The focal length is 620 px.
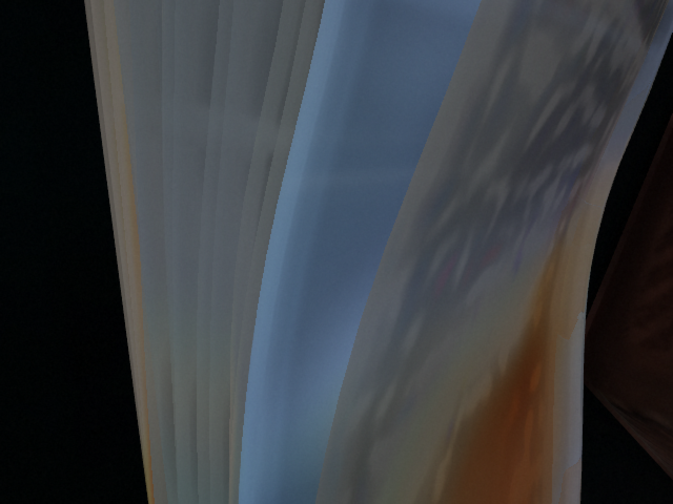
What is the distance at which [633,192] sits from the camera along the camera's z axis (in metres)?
0.28

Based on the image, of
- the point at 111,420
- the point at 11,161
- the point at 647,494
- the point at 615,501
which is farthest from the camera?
the point at 647,494

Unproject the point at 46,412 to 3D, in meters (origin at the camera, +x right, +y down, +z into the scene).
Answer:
(-0.058, 0.032, 0.124)

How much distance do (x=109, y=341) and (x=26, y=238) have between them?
0.03m

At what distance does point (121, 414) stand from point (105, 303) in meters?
0.03

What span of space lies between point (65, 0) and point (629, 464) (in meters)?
0.34

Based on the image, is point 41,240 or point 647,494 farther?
point 647,494

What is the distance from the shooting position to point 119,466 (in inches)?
5.36

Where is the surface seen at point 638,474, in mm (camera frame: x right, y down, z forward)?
(166, 122, 341)

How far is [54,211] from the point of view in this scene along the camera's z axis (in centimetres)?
11.9

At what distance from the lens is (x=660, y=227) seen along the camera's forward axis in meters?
0.26

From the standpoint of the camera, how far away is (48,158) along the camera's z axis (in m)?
0.12

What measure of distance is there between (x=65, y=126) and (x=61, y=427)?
60 mm

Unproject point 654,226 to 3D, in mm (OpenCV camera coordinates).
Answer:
(134, -11, 263)

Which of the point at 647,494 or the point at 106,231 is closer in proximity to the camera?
the point at 106,231

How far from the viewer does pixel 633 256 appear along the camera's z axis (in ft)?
0.86

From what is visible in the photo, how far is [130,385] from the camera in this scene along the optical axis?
13.5 centimetres

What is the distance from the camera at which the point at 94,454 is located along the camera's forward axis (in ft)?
0.43

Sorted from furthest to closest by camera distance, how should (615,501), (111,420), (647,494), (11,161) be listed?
(647,494) > (615,501) > (111,420) > (11,161)

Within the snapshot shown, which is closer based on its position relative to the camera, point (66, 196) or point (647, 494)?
point (66, 196)

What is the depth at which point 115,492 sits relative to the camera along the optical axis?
0.14 meters

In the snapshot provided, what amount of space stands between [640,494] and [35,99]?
363 mm

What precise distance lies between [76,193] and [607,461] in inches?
11.38
